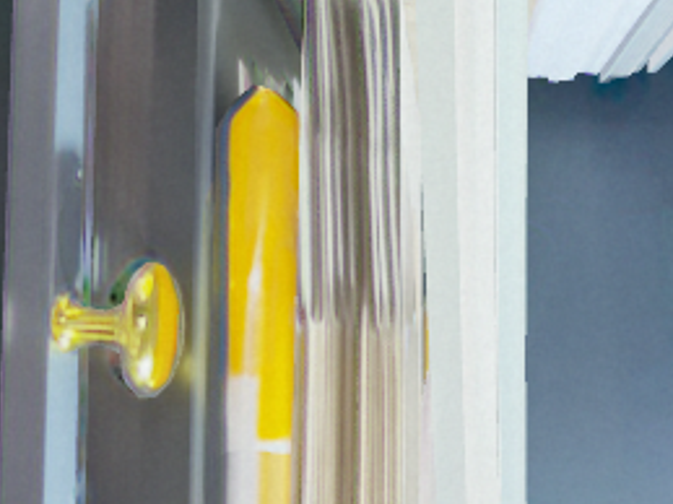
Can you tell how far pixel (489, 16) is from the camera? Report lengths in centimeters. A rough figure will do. Maybe 7 centimeters.
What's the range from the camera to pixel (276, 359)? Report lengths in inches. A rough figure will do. Around 9 inches.
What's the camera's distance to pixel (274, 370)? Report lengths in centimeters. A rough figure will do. Roughly 24 centimeters.
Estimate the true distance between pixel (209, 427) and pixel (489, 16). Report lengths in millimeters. Roughly 193 millimeters.
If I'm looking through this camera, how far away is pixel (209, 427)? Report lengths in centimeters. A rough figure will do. About 25 centimeters from the camera.
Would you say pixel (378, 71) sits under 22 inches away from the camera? Yes.
